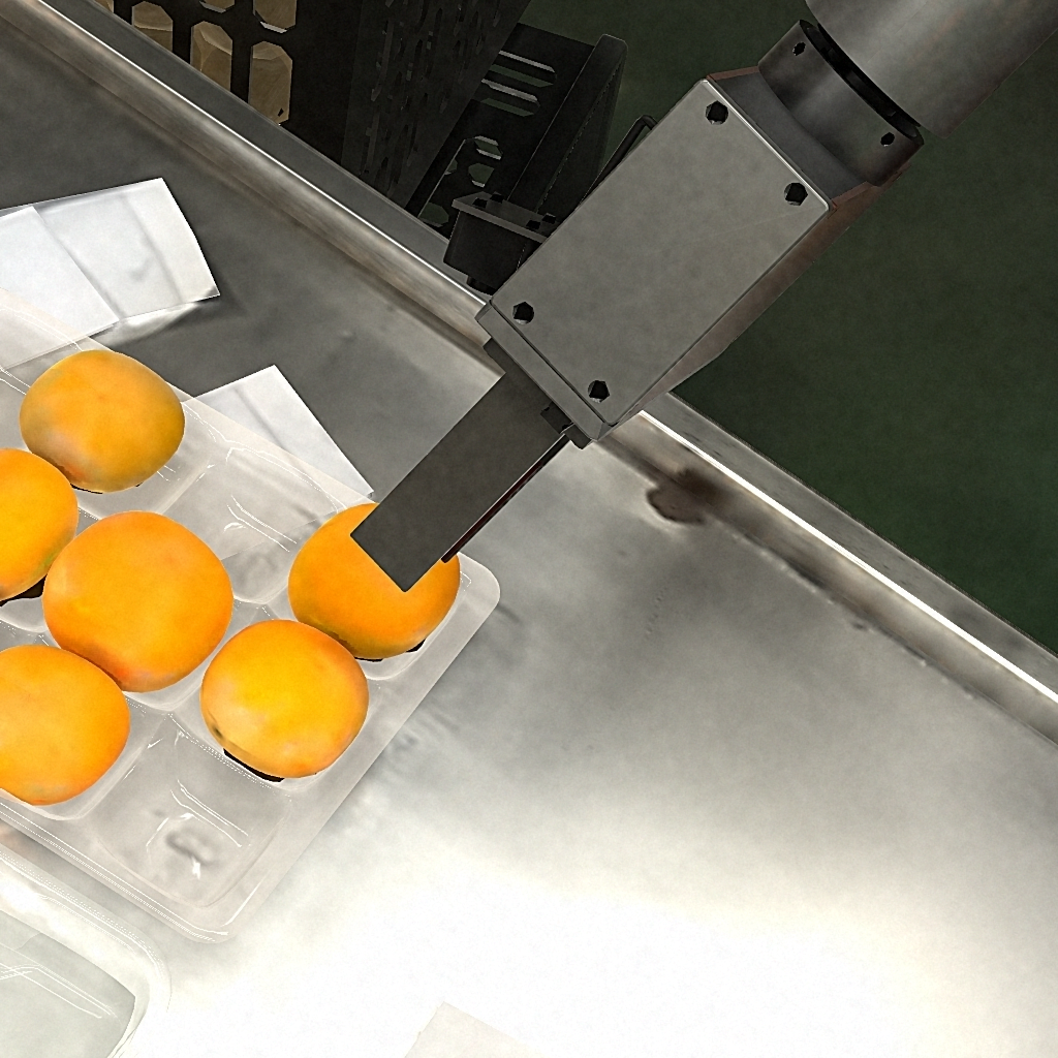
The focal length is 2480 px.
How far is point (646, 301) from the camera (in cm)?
59.9
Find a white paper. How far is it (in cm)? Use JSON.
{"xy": [156, 266], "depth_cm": 88.5}
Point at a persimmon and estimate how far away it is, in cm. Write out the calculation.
Location: (149, 613)
Edges: (67, 545), (211, 653)
Span in pixels = √((211 − 67)² + (653 − 545)²) = 180 px
True span ≈ 5.4 cm
Distance from the camera = focal length × true span / span in pixels = 2480 × 5.4 / 180 = 74.4 cm
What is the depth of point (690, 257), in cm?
59.3
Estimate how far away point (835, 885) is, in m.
0.769
